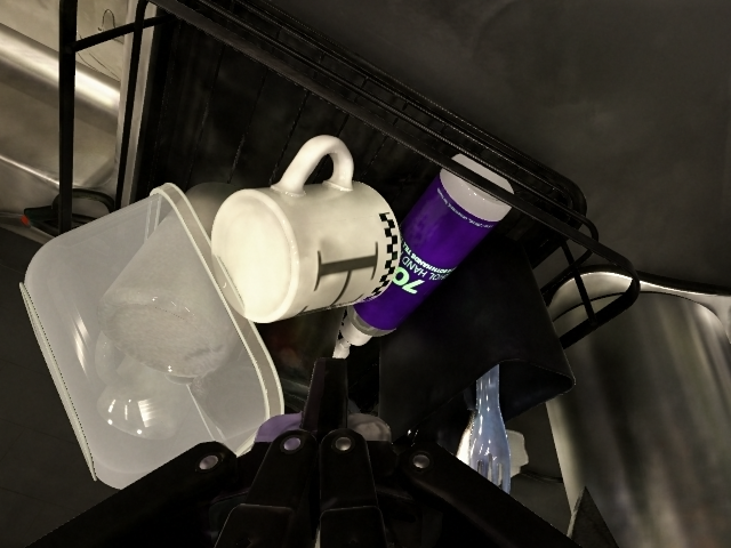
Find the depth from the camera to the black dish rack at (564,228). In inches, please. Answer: approximately 8.8 in
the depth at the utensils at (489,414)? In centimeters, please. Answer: approximately 30.2 cm
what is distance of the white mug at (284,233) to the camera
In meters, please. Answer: approximately 0.226 m
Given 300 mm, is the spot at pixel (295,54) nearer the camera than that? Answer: yep
